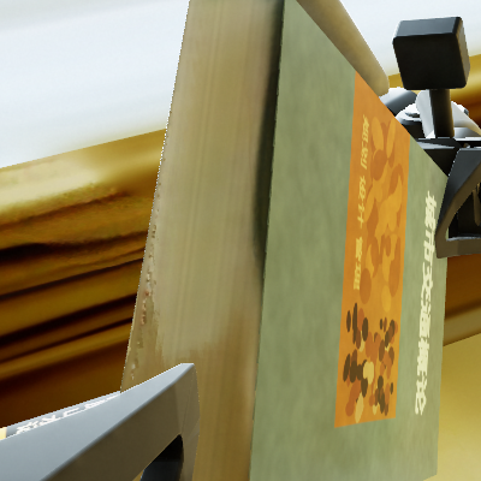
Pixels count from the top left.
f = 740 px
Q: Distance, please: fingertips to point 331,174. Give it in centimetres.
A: Approx. 13 centimetres.
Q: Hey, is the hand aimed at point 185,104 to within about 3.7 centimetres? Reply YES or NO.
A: NO.
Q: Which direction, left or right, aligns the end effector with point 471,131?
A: Right.
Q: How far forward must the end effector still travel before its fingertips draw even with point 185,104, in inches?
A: Approx. 5 inches.
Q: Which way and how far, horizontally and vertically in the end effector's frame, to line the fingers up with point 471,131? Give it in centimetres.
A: Right 9 centimetres; down 5 centimetres.
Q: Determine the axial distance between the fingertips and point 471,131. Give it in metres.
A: Approx. 0.39 metres.
